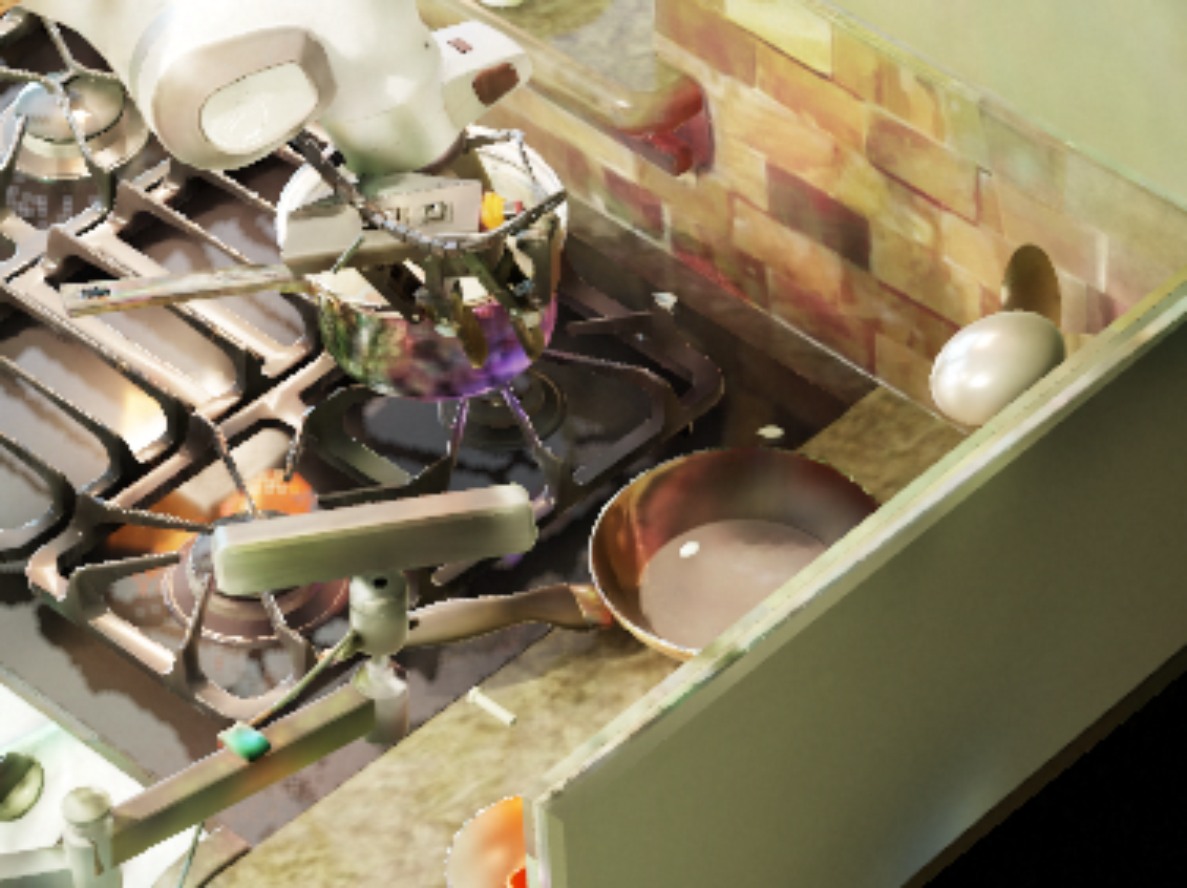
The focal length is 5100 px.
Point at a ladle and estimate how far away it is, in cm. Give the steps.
Location: (993, 360)
Opposite edges: (938, 405), (1047, 318)
Size in the image = sqrt((1047 - 938)^2 + (405 - 318)^2) = 139 px
Actual size: about 8.5 cm
Depth = focal length * actual size / size in the image = 5100 * 8.5 / 139 = 311.9 cm
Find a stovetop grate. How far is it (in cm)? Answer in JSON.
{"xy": [42, 303], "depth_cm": 352.9}
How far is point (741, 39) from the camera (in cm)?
341.9
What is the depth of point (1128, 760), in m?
3.40
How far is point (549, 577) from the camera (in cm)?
338.1
